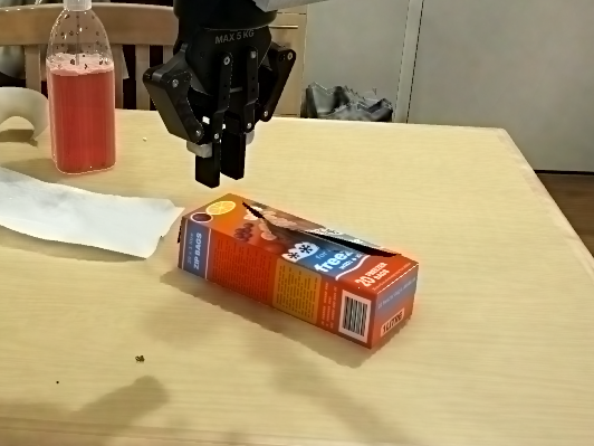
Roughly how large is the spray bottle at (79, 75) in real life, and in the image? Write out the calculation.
Real size ≈ 19.0 cm
Opposite edges: (76, 11), (85, 173)
Apparent size = √((85 − 76)² + (173 − 11)²) = 162 px
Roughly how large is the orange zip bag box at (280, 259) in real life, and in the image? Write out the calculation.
Real size ≈ 22.9 cm
Opposite edges: (182, 220), (411, 312)
Apparent size = √((411 − 182)² + (312 − 220)²) = 247 px
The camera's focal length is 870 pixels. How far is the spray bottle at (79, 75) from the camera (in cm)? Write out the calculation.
Depth = focal length × real size ÷ apparent size = 870 × 19.0 ÷ 162 = 102.0 cm
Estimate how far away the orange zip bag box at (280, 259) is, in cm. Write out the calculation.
Depth = focal length × real size ÷ apparent size = 870 × 22.9 ÷ 247 = 80.7 cm
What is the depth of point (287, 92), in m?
2.424
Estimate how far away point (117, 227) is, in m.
0.929
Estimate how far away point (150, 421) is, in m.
0.645
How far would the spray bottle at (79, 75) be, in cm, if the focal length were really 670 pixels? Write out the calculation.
Depth = focal length × real size ÷ apparent size = 670 × 19.0 ÷ 162 = 78.6 cm
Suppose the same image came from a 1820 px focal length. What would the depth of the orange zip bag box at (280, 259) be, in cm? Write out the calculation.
Depth = focal length × real size ÷ apparent size = 1820 × 22.9 ÷ 247 = 168.7 cm
